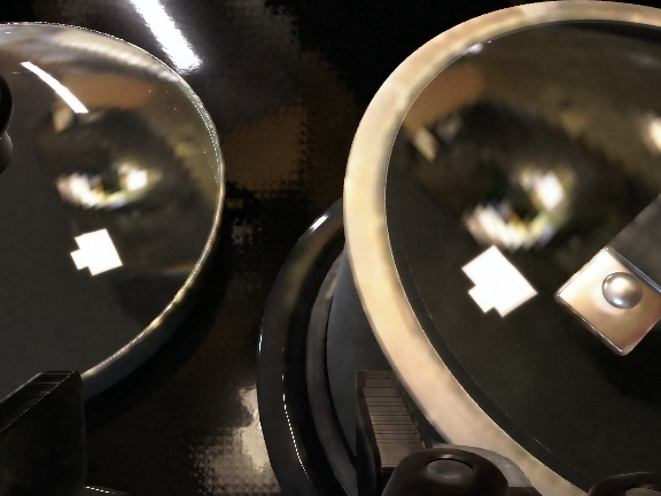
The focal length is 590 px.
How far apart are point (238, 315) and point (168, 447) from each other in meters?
0.064

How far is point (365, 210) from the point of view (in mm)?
152

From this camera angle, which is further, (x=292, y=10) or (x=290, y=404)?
(x=292, y=10)

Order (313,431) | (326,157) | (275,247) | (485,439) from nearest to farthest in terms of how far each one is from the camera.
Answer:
1. (485,439)
2. (313,431)
3. (275,247)
4. (326,157)

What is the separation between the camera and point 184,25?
0.359m

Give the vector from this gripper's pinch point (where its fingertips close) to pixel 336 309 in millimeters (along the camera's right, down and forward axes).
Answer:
(23, -11, 93)

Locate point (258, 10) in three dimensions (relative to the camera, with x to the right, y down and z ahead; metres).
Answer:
(-0.045, -0.149, 0.371)

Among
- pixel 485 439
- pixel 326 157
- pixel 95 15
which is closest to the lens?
pixel 485 439

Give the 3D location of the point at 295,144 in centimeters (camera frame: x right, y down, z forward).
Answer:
(-1.9, -5.6, 32.1)

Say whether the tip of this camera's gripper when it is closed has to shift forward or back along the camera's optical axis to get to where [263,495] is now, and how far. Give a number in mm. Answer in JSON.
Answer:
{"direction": "forward", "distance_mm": 123}

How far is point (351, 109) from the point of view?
337 millimetres

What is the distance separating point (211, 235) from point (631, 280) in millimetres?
167

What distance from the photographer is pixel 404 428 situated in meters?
0.080

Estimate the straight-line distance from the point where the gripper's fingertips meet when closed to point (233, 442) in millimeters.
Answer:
141

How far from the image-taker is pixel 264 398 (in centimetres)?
25.0

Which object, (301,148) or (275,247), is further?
(301,148)

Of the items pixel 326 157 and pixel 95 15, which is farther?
pixel 95 15

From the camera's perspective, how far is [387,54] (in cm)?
36.1

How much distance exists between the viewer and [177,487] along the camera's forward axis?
0.232m

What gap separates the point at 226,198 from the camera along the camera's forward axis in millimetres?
300

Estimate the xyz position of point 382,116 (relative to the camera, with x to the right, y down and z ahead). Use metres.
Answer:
(0.015, -0.037, 0.168)

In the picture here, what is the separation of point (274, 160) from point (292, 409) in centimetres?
13.3

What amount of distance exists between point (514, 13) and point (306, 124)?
0.152m

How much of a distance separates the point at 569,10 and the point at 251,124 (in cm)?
17.7

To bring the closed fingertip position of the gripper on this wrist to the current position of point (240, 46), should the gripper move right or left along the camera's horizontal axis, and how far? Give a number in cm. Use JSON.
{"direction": "left", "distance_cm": 3.3}

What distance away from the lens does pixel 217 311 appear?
270 millimetres

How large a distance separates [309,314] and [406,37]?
194 mm
